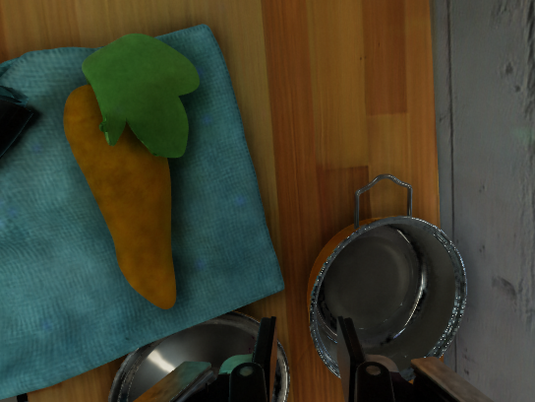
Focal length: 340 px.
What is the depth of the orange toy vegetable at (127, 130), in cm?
14.7
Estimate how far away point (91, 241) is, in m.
0.169
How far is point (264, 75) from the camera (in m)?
0.191
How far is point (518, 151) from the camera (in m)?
0.174
